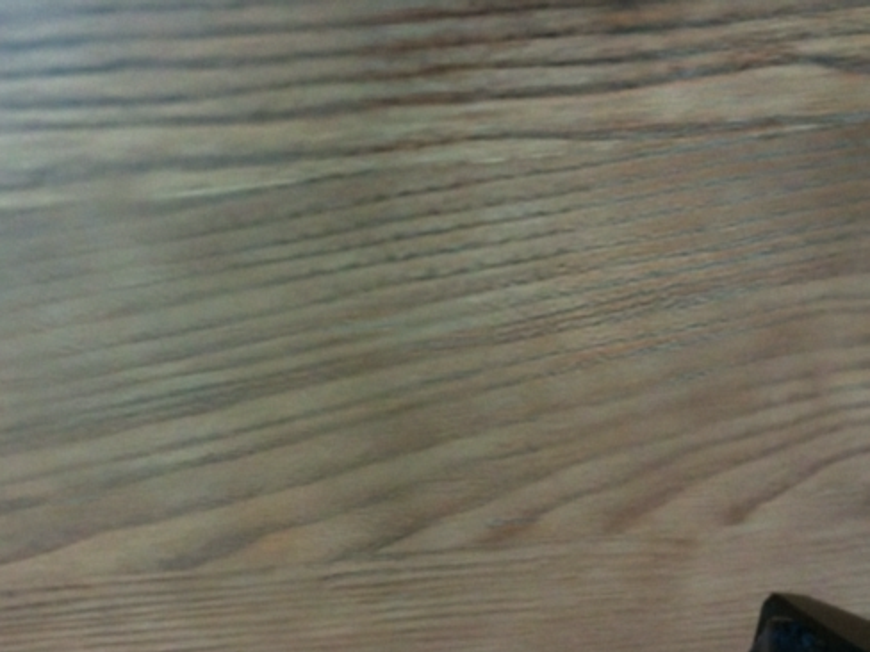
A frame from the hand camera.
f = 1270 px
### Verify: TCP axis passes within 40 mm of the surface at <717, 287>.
no

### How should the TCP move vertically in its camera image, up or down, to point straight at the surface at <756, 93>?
up

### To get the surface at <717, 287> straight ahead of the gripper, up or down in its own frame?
down

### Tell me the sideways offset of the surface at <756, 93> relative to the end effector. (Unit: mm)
94 right

